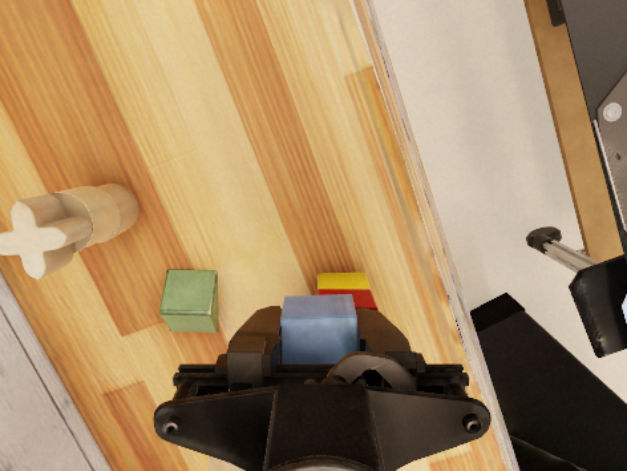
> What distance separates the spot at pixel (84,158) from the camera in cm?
Depth: 27.8 cm.
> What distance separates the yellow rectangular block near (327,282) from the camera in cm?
Depth: 27.5 cm.
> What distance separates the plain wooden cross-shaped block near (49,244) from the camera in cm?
Depth: 20.2 cm.
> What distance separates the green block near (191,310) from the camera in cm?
Depth: 27.8 cm.
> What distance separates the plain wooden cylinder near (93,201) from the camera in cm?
Depth: 23.3 cm.
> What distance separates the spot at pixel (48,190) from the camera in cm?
Depth: 28.2 cm.
